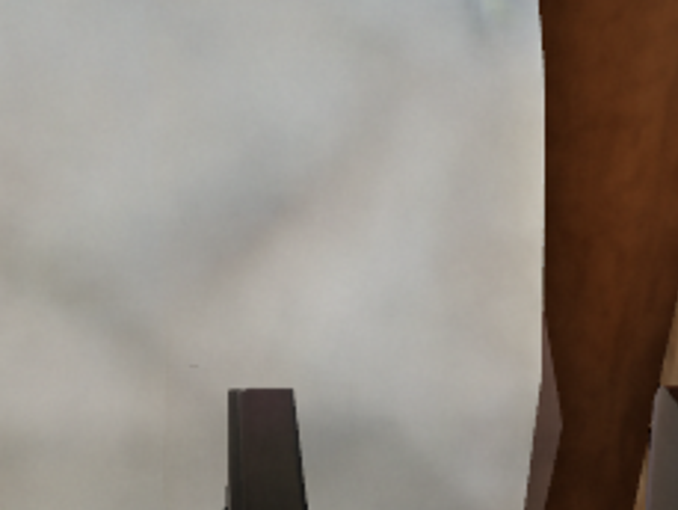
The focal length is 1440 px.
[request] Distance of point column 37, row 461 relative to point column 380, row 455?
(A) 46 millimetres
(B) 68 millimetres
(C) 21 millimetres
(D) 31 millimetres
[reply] (A) 46 millimetres
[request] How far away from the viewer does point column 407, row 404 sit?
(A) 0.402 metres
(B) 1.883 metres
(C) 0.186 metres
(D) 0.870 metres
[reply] (C) 0.186 metres
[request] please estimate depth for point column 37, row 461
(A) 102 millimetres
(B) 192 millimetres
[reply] (B) 192 millimetres
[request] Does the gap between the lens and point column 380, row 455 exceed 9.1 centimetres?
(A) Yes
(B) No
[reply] (A) Yes
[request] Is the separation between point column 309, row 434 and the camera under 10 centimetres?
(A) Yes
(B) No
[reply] (B) No
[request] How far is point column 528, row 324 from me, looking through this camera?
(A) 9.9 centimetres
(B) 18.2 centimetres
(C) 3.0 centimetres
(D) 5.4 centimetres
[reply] (B) 18.2 centimetres
